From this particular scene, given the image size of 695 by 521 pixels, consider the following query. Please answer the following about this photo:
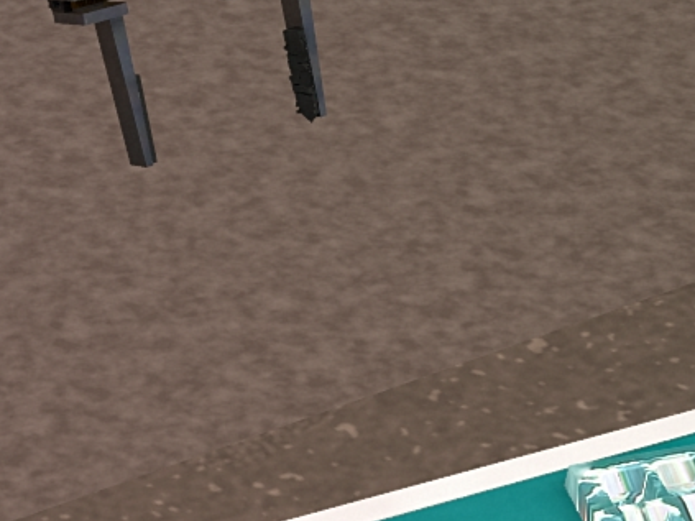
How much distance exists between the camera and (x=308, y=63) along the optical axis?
6.173ft

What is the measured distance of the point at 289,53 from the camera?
1.895 metres

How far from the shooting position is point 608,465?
1.886 m

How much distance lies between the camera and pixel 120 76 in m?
1.831
